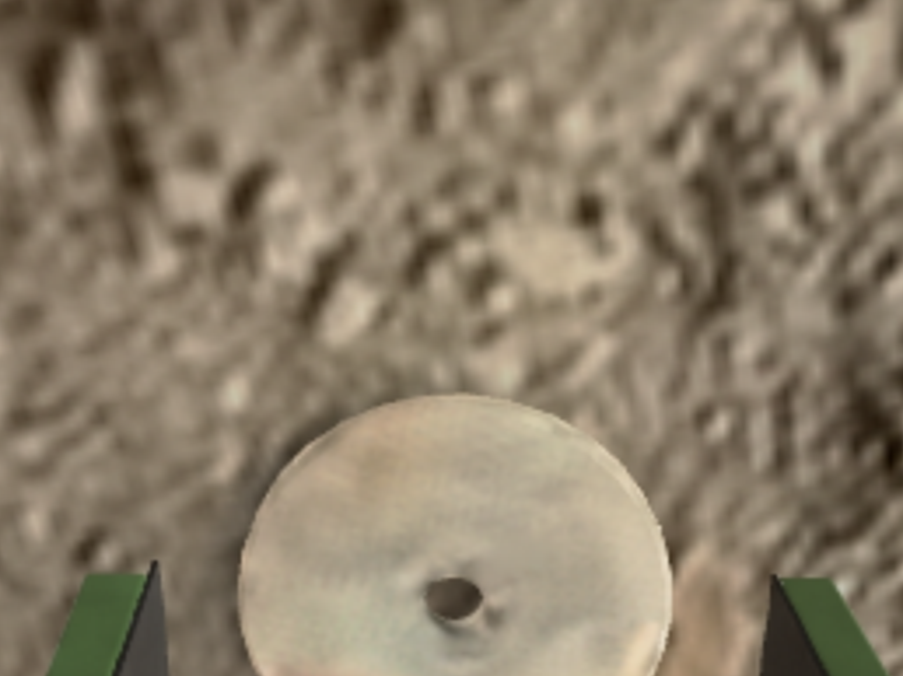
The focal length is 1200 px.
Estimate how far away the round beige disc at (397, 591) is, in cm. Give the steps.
Physical span ≈ 5.6 cm
Edge pixels: (238, 591), (672, 591)
Apparent span = 672 - 238 = 434 px
Depth = focal length · physical span / apparent span = 1200 · 5.6 / 434 = 15.5 cm
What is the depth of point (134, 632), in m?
0.124
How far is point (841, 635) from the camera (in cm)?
12.3
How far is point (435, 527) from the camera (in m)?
0.153
